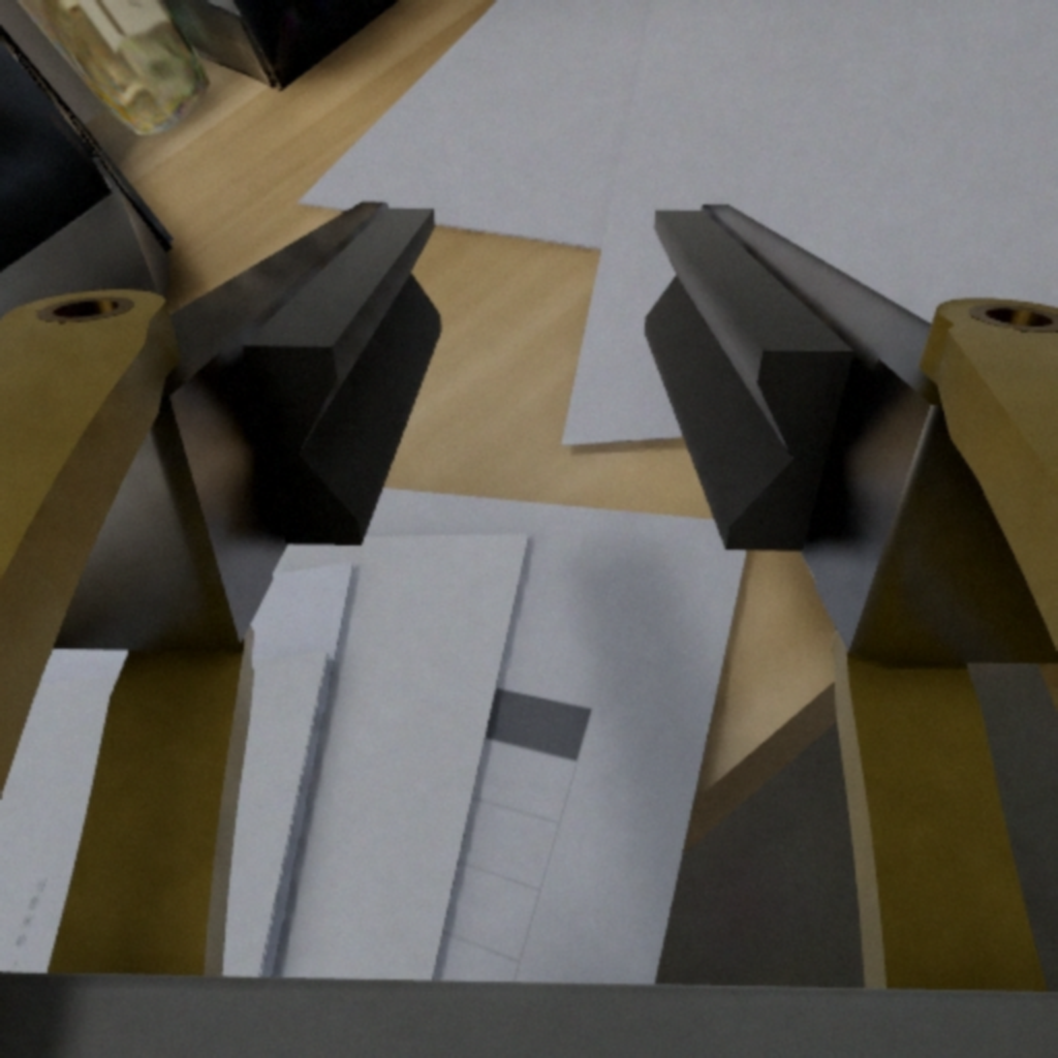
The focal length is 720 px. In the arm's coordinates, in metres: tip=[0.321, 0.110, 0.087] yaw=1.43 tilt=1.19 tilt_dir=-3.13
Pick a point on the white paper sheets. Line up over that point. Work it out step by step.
White paper sheets: at (306, 596)
Going straight down, the gripper lands at: (629, 489)
Offset right in the image ≈ -0.082 m
Offset up in the image ≈ -0.020 m
Image right, in the arm's axes = (cos(yaw), sin(yaw)) = (cos(1.43), sin(1.43)) = (0.140, 0.990)
Image up, in the arm's axes = (-sin(yaw), cos(yaw)) = (-0.990, 0.140)
Move = offset right * image right + offset up * image up = -0.082 * (0.140, 0.990) + (-0.020) * (-0.990, 0.140) = (0.008, -0.084) m
Goal = tip + move = (0.321, 0.110) + (0.008, -0.084) = (0.329, 0.026) m
Length of the move = sqrt(0.008^2 + (-0.084)^2) = 0.084 m
Lined up to begin with (within 0.02 m)? 0.084 >= 0.02, so no
